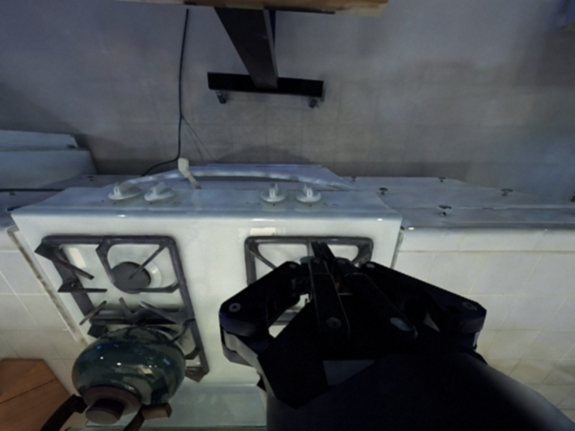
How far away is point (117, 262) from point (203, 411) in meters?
0.471

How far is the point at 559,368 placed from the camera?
1.575 ft

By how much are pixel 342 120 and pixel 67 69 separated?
1.640 meters

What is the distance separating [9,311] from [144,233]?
41.5 cm

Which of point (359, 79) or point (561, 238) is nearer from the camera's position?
point (561, 238)

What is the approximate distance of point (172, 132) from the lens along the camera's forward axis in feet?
3.638

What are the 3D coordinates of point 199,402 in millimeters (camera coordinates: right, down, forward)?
(-251, 535, 492)

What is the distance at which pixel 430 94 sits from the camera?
1.029 meters

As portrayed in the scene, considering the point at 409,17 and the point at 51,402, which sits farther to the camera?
the point at 409,17

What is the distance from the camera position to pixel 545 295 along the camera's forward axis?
1.281 ft

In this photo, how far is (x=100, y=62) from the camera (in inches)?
38.74

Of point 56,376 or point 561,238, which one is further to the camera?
point 56,376

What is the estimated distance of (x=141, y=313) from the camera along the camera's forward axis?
417 mm

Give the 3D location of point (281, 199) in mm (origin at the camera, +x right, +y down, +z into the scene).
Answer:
(-13, -34, 364)

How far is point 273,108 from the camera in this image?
105.8 cm

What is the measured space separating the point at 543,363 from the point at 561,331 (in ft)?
0.413

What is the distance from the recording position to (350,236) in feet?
1.140
